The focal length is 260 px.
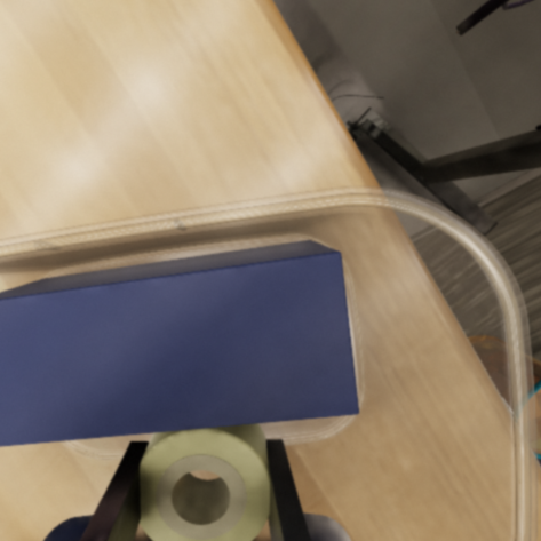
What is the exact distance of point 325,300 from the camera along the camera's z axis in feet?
0.281

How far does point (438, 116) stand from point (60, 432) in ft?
4.441

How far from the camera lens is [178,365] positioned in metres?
0.085

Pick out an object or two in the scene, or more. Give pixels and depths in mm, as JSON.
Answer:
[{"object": "blue box", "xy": [232, 344], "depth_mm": 85}]

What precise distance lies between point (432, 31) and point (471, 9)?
146 mm

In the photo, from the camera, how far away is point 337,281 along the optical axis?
0.085 metres

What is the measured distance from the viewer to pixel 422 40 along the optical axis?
0.975 m

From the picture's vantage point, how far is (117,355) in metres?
0.081

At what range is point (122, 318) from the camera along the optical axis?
0.079 m

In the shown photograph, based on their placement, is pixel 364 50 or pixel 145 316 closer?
pixel 145 316

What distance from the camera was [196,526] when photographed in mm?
98

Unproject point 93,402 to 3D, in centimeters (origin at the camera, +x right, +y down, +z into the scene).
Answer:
(-6.4, 4.4, 8.4)

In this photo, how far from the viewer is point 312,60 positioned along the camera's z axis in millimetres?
934

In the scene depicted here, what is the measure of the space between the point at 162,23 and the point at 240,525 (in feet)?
0.646

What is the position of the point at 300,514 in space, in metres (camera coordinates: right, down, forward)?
(0.005, 0.068, 0.086)

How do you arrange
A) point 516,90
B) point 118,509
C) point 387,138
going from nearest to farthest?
point 118,509
point 387,138
point 516,90

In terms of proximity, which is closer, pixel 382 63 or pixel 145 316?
pixel 145 316

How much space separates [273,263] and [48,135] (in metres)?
0.120
